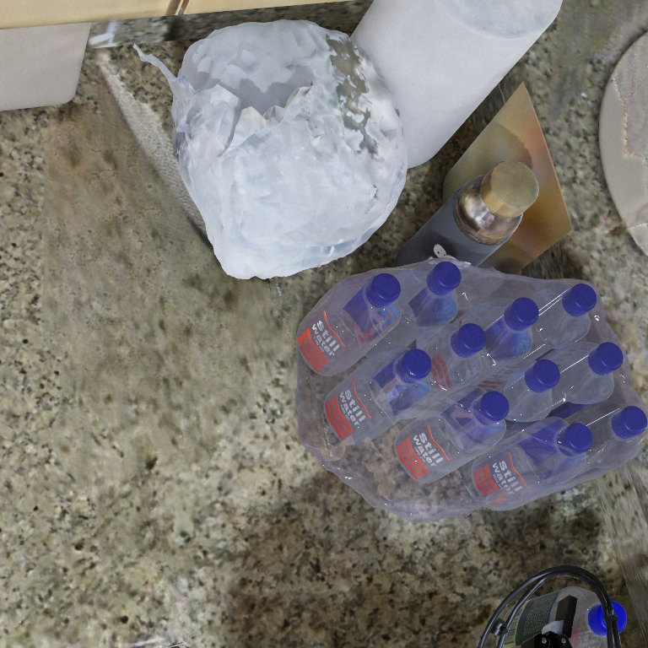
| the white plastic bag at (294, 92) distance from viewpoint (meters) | 1.26 |
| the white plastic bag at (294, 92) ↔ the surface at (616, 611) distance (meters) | 0.54 |
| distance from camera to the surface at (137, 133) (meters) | 1.44 |
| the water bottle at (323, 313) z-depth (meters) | 1.33 |
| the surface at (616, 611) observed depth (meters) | 1.23 |
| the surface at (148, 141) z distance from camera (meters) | 1.44 |
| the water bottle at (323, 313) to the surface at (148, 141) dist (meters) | 0.28 |
